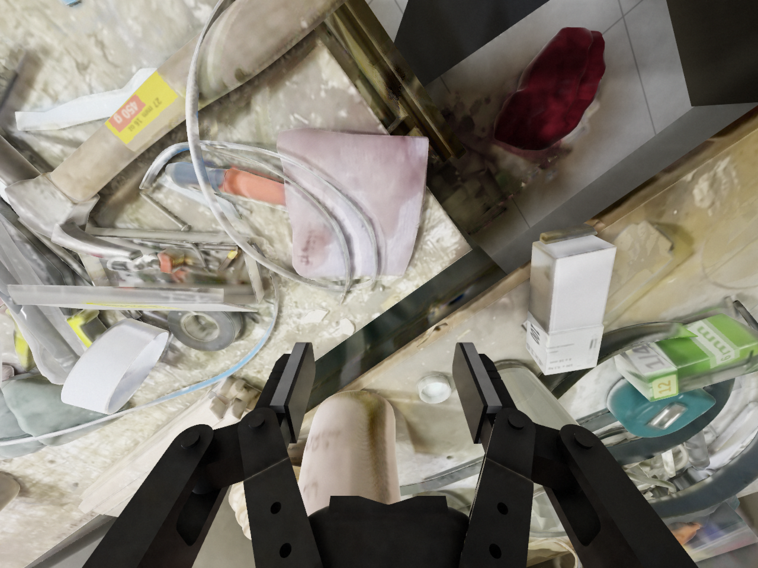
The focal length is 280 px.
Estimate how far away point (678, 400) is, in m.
0.242
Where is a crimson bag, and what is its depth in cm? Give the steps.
Pixel: (567, 88)
Opposite edges: (524, 70), (585, 110)
Size in the image = √((585 - 524)² + (110 - 70)²) = 73 px
Actual size ≈ 21.6 cm
Distance = focal length × actual size / size in the image = 280 × 21.6 / 73 = 82.8 cm
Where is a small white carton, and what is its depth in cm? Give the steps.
Pixel: (566, 342)
Opposite edges: (565, 372), (575, 225)
Size in the image = √((575 - 565)² + (372 - 225)²) = 147 px
Actual size ≈ 11.1 cm
Distance = focal length × actual size / size in the image = 280 × 11.1 / 147 = 21.1 cm
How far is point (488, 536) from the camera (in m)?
0.062
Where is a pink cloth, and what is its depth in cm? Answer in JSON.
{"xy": [394, 188], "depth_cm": 22.6}
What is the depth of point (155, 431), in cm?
39.2
